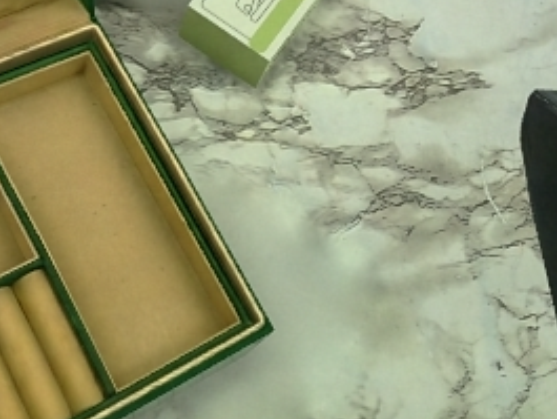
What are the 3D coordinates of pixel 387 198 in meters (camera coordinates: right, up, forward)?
(0.061, 0.006, 0.529)

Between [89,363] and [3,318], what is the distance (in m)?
0.04

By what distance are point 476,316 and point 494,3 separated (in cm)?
20.7

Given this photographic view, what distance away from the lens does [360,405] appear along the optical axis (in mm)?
487

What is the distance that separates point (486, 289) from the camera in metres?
0.53

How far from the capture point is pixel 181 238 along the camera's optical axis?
0.44 meters

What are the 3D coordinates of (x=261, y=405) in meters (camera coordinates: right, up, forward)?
(-0.008, -0.094, 0.474)

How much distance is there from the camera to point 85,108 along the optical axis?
18.11 inches

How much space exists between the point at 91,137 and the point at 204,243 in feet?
0.26

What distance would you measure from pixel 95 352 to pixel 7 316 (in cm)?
4.0

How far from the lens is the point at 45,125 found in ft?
1.48

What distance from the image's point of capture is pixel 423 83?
0.56m

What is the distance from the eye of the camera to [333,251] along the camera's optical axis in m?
0.51

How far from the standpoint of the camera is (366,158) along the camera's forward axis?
1.751ft

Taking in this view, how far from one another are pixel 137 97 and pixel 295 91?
0.408ft

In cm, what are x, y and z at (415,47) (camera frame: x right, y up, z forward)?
(8.3, 9.9, 56.8)

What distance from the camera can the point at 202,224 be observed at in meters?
0.43

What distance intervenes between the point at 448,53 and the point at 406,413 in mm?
218
